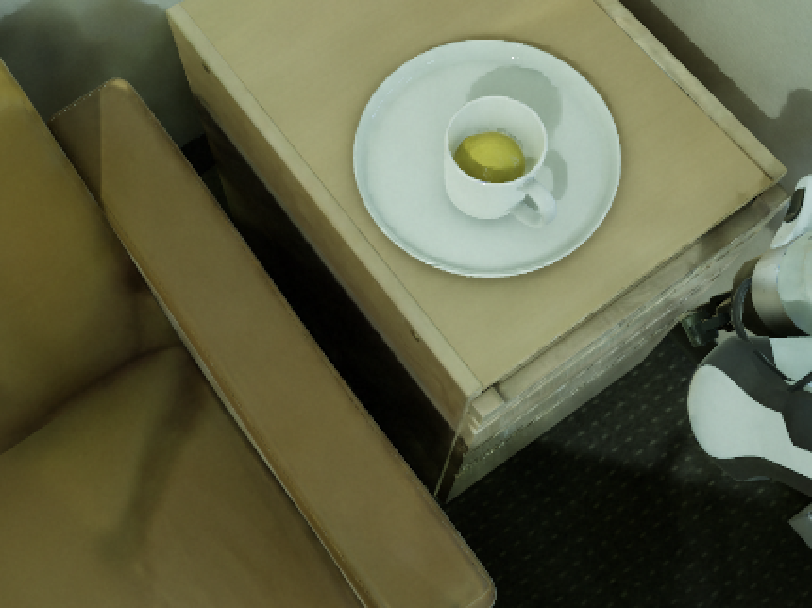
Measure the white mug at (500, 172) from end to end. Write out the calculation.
Physical size ≈ 11.6 cm
Endpoints: (500, 96), (500, 216)
Apparent size = 216 − 96 = 120 px
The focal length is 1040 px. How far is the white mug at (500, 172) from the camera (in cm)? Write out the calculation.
Distance from the camera = focal length × physical size / apparent size = 1040 × 11.6 / 120 = 100.5 cm
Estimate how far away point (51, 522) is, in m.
1.257
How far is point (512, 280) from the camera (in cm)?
102.1
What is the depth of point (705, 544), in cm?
160.1
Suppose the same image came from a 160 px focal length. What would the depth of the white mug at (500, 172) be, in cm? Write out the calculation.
Distance from the camera = focal length × physical size / apparent size = 160 × 11.6 / 120 = 15.5 cm
